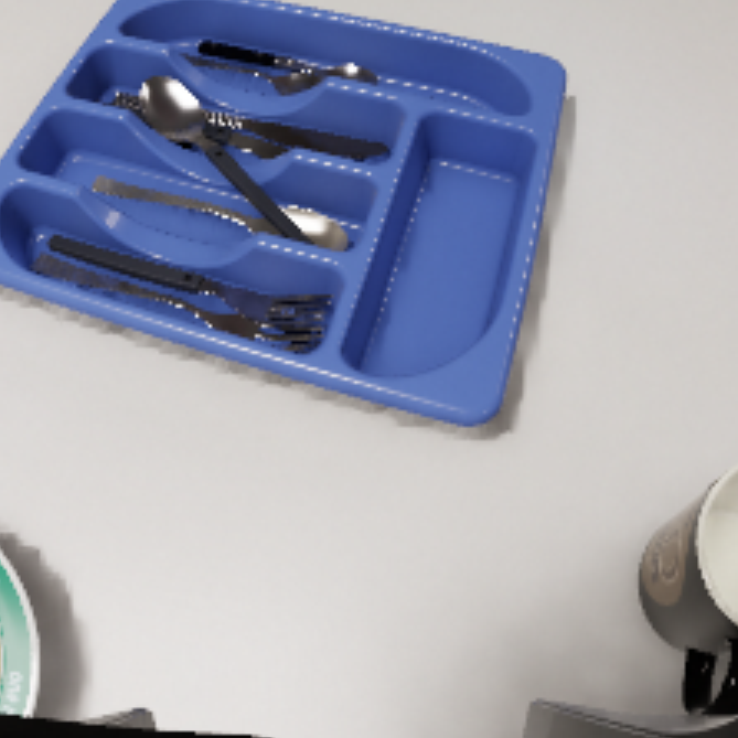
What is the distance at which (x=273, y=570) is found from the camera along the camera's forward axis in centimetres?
41.6

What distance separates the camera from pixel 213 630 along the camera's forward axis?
401mm

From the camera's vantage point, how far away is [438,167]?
531mm

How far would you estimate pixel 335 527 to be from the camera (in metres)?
0.427

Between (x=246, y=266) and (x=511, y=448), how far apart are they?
0.187m

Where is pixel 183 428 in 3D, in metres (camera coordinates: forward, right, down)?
(0.449, -0.105, 0.036)

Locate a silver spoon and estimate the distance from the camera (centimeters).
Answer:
(177,120), 52.7 centimeters

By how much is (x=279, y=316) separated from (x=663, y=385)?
0.774 feet

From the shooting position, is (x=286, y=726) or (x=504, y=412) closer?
(x=286, y=726)

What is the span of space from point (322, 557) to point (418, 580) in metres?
0.052

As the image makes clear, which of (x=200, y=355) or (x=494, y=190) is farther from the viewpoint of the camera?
(x=494, y=190)

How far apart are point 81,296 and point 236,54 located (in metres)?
0.247

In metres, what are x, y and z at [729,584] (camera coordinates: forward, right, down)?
(0.407, 0.199, 0.126)

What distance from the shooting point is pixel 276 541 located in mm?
423

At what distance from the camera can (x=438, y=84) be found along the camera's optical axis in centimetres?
55.9

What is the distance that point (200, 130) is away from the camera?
521 millimetres

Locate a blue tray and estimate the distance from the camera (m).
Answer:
(412, 282), 0.490 m

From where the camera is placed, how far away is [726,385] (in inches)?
18.29

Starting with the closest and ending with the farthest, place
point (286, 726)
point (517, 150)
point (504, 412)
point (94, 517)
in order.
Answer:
point (286, 726)
point (94, 517)
point (504, 412)
point (517, 150)
